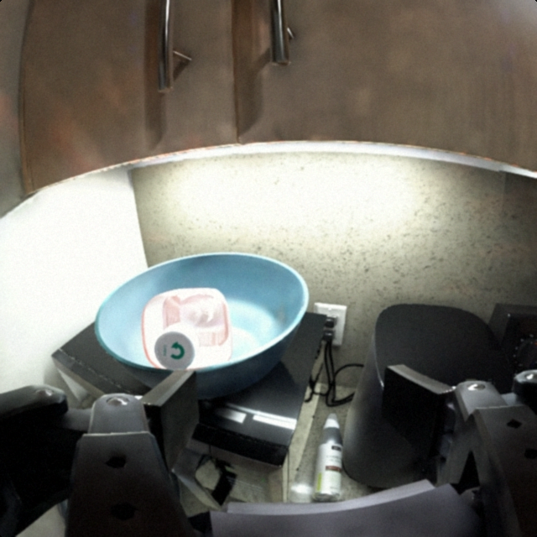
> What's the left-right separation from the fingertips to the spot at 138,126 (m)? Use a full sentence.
The left/right displacement of the spot at 138,126 relative to the tool tip is 0.14 meters to the left.
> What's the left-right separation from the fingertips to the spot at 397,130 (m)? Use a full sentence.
The left/right displacement of the spot at 397,130 relative to the tool tip is 0.08 meters to the right.
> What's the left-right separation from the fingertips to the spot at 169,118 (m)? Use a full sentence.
The left/right displacement of the spot at 169,118 relative to the tool tip is 0.10 meters to the left.
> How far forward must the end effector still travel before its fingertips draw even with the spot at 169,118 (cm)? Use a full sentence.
Moving straight along its axis, the tool tip reaches the level of the spot at 169,118 after 8 centimeters.
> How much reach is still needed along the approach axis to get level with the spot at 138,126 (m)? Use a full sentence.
The forward distance from the fingertips along the gripper's pointing direction to the spot at 138,126 is 0.09 meters.
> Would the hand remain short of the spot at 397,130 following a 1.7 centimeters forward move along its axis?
yes
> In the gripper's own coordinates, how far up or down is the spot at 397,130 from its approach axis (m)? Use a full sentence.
The TCP, moving up or down in the gripper's own frame to center on the spot at 397,130, needs to go 0.15 meters up.
